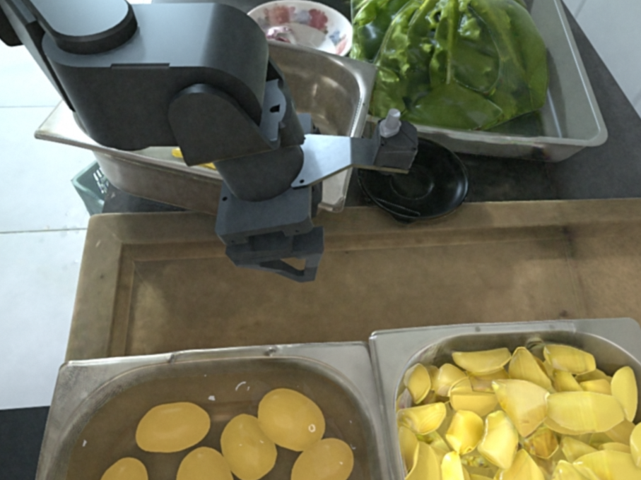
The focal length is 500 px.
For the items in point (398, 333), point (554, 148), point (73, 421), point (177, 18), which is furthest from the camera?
point (554, 148)

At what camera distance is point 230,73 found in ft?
0.82

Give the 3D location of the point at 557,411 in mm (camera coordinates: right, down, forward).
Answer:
(204, 147, 429)

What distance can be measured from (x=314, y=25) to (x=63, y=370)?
2.142 feet

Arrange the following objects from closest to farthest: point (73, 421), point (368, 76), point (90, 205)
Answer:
point (73, 421)
point (368, 76)
point (90, 205)

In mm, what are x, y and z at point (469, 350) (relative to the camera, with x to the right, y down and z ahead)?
(142, 105, 475)

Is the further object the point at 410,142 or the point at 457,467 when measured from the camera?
the point at 457,467

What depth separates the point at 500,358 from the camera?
1.535ft

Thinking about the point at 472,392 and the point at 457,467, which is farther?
the point at 472,392

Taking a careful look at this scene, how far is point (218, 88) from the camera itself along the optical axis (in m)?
0.26

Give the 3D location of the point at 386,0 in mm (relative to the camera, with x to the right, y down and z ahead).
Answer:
(97, -354, 733)

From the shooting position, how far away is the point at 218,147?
11.07 inches

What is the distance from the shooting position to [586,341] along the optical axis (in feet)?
1.56

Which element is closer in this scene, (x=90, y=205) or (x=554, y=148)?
(x=554, y=148)

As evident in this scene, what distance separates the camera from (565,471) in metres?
0.41

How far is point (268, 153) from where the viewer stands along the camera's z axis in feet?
1.00

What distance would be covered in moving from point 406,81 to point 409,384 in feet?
1.45

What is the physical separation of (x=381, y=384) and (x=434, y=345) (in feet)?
0.21

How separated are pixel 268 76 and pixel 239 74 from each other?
2.71 inches

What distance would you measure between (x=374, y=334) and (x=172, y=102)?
0.28 m

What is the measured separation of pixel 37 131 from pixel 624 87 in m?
0.88

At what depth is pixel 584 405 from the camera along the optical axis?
1.416ft

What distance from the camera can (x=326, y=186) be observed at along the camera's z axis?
1.671 feet
